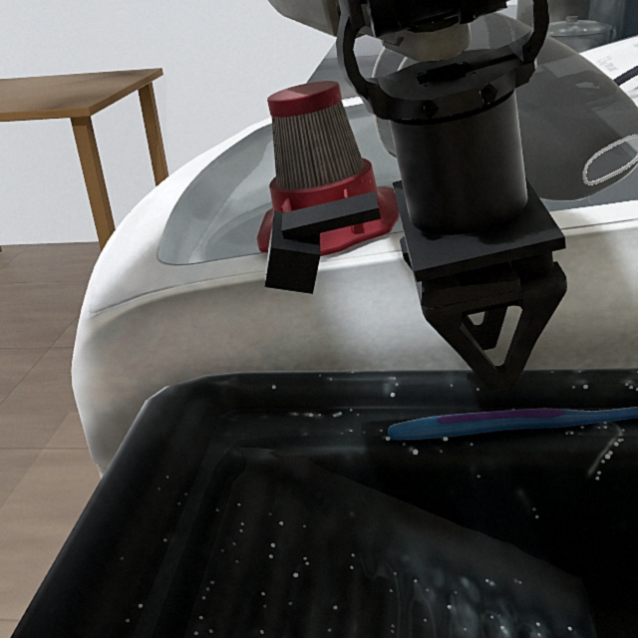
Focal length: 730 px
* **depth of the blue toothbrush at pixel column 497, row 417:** 422mm.
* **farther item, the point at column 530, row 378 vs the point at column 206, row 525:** The point at column 530, row 378.
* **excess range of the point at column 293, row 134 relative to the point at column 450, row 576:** 89mm.
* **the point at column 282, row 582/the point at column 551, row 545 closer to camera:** The point at column 282, row 582.
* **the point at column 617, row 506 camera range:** 415mm.
